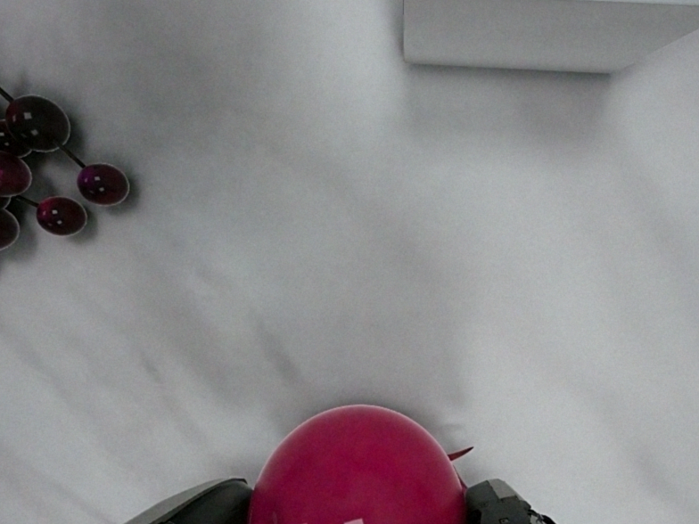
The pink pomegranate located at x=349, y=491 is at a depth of twelve centimetres.
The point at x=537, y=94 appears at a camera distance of sixteen centimetres.
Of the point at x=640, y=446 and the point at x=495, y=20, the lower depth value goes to the point at x=495, y=20.
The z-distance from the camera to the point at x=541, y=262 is seventeen centimetres.
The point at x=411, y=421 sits fifteen centimetres from the camera.
